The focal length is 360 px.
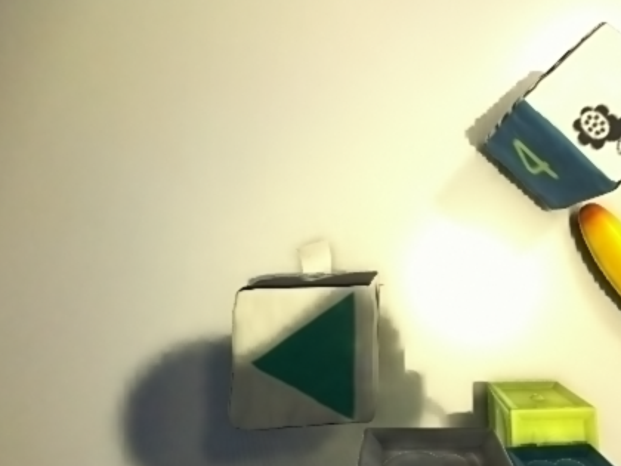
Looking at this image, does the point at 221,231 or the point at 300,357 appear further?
the point at 221,231

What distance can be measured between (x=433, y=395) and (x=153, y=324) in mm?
221

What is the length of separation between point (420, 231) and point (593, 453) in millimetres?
177

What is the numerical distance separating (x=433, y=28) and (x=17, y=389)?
0.428m

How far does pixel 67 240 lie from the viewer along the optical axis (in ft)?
1.108

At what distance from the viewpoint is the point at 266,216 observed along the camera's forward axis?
0.994ft

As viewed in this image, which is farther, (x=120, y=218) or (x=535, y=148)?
(x=120, y=218)

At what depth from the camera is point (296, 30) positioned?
0.311 meters

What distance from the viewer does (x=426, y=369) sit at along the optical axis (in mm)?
264

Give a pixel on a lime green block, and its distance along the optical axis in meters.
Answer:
(507,409), 0.204 meters

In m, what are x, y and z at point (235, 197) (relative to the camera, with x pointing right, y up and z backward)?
(-0.051, 0.028, -0.310)

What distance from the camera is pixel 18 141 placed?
0.355m

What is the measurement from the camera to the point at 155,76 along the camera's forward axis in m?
0.335

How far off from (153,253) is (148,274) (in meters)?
0.016

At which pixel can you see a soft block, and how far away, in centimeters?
(323, 351), 20.2 centimeters

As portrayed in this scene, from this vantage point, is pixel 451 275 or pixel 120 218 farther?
pixel 120 218

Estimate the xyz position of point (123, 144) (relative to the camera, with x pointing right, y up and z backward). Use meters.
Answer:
(-0.139, 0.072, -0.335)

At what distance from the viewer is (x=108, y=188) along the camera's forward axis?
334mm

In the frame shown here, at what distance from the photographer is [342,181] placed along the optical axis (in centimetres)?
29.1
